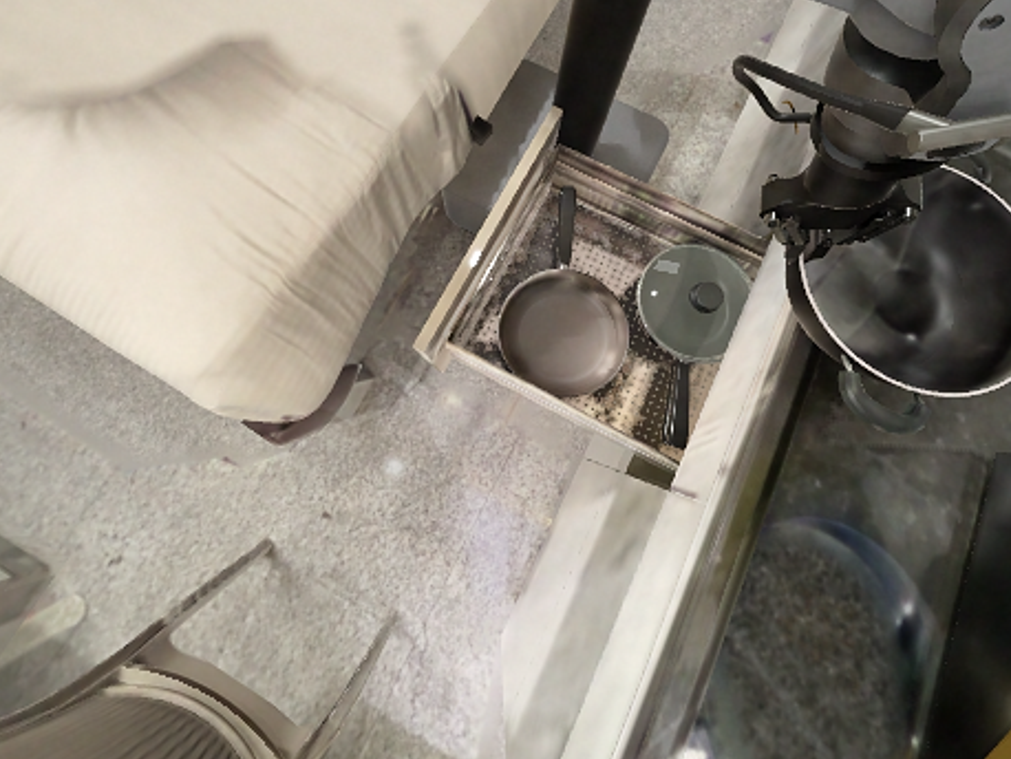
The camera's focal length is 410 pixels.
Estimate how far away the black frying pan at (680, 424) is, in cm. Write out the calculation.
Physical size ≈ 15.2 cm
Edges: (676, 447), (681, 360)
Apparent size = √((681 − 676)² + (447 − 360)²) = 87 px
Depth = focal length × physical size ÷ apparent size = 410 × 15.2 ÷ 87 = 71.6 cm
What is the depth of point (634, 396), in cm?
76.7
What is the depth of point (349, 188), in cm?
67.4
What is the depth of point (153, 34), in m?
0.732
